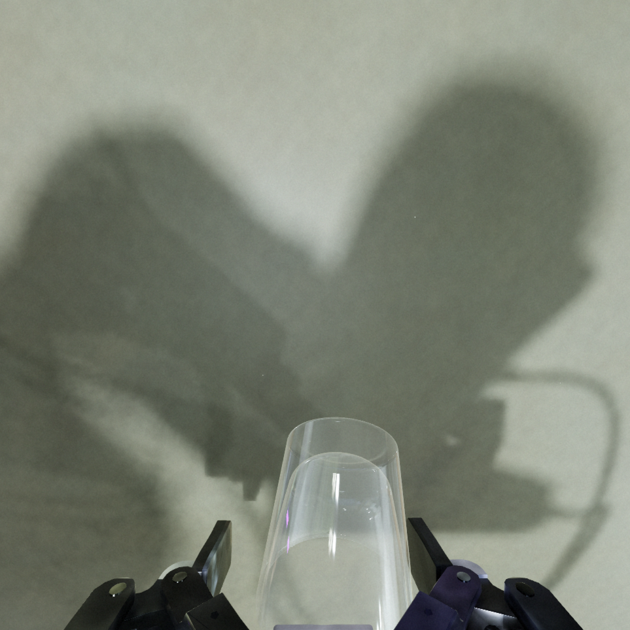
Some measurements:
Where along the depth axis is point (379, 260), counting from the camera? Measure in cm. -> 15.6 centimetres
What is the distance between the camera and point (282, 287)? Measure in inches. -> 6.3 inches
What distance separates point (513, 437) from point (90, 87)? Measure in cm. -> 26.2 centimetres
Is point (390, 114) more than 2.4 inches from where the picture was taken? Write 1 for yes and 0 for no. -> 1
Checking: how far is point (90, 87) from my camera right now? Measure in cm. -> 13.7 centimetres
